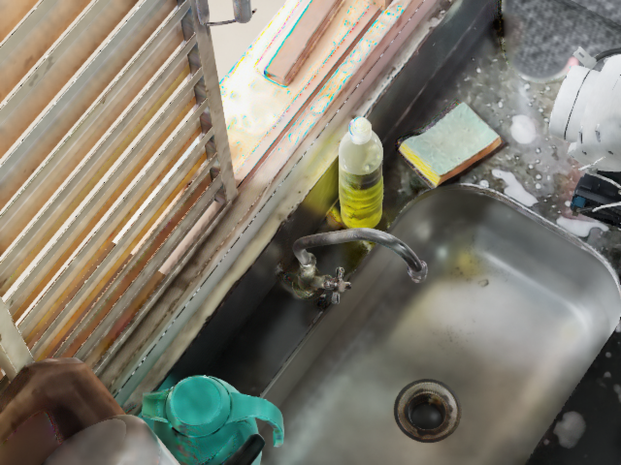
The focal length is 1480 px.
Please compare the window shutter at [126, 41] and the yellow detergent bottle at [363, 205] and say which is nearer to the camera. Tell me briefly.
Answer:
the window shutter
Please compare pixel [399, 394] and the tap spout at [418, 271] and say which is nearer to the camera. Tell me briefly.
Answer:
the tap spout at [418, 271]
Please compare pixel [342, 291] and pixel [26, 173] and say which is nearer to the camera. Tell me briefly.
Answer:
pixel [26, 173]
